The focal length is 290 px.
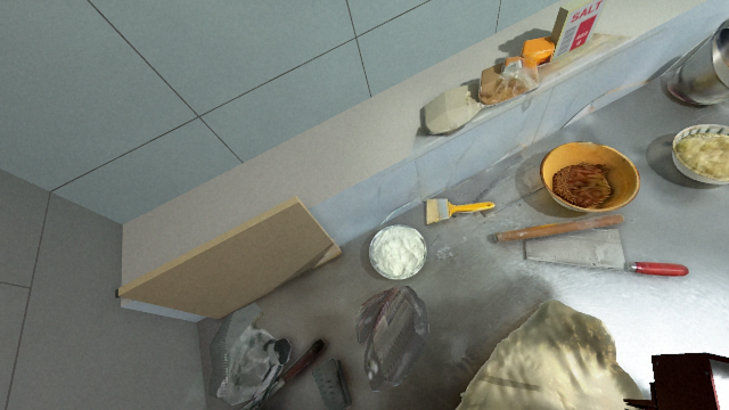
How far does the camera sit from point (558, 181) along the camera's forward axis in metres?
0.828

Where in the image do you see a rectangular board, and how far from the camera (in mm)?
(205, 276), 677 mm

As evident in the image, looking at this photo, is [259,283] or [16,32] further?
[259,283]

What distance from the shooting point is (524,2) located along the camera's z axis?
0.802 m

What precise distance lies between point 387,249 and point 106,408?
0.656 meters

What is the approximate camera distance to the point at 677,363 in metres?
0.326

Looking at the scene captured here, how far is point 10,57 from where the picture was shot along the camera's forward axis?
18.43 inches

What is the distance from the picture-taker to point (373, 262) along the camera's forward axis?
81.1 centimetres

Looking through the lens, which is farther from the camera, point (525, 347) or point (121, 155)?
point (121, 155)

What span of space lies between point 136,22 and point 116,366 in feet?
2.154

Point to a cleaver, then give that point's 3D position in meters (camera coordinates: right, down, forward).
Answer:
(601, 254), at (0.582, 0.121, 0.723)

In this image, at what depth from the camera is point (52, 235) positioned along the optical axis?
611 mm

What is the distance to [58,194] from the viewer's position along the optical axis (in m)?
0.665

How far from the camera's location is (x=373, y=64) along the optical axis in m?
0.750

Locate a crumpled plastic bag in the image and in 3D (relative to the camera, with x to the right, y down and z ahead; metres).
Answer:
(239, 367), at (-0.316, 0.411, 0.747)

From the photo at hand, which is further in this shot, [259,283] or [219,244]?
[259,283]

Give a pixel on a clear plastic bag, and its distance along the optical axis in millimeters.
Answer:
(395,321), 664 millimeters

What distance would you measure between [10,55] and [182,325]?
679 mm

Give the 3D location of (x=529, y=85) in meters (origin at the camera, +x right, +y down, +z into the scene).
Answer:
(0.389, -0.282, 0.698)

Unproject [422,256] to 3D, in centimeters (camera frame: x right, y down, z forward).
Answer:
(15.5, 13.9, 79.4)

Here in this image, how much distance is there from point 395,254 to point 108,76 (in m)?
0.717
